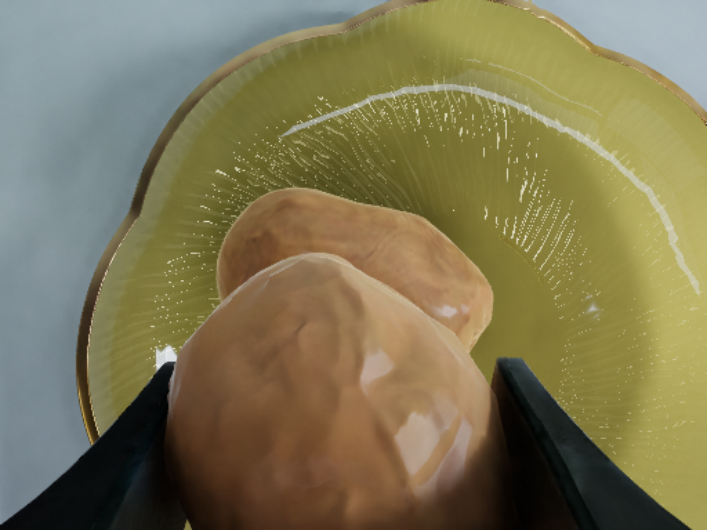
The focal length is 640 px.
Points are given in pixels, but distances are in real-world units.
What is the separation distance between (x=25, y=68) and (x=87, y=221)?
59mm

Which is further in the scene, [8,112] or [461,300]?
[8,112]

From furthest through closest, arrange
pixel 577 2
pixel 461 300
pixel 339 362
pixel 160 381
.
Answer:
pixel 577 2
pixel 461 300
pixel 160 381
pixel 339 362

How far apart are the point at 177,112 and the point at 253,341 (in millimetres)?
121

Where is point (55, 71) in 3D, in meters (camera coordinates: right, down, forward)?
(-0.108, -0.070, 0.233)

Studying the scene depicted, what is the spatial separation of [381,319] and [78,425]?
173mm

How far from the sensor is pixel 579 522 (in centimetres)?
8.8

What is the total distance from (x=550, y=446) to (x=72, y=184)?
7.68 inches

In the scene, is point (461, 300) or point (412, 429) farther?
point (461, 300)

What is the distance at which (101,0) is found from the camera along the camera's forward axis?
236 millimetres

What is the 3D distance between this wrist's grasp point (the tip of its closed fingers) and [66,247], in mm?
144

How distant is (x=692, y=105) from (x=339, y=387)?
0.642ft

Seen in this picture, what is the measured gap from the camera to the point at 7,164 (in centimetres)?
23.0

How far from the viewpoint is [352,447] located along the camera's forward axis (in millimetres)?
96

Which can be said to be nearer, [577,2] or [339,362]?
[339,362]

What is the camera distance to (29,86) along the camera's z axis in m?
0.23

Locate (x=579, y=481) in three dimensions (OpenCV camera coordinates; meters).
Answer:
(0.034, 0.032, 0.096)

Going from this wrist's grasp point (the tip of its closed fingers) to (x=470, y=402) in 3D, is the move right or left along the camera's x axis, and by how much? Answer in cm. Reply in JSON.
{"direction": "right", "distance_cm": 2.1}

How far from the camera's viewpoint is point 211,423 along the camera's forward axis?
0.332ft

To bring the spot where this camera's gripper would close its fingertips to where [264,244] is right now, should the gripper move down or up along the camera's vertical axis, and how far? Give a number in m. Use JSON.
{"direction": "up", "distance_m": 0.033}

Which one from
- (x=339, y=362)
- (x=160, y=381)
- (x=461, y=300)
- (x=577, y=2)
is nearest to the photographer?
(x=339, y=362)

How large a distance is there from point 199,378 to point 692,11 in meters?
0.27

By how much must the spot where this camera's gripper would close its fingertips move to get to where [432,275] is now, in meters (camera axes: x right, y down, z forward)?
(0.025, -0.024, 0.058)

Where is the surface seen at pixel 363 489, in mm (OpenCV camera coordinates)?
(2, 34, 97)

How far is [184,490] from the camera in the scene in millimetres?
107

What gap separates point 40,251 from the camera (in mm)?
231

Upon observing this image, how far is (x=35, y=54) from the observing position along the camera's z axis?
0.760 ft
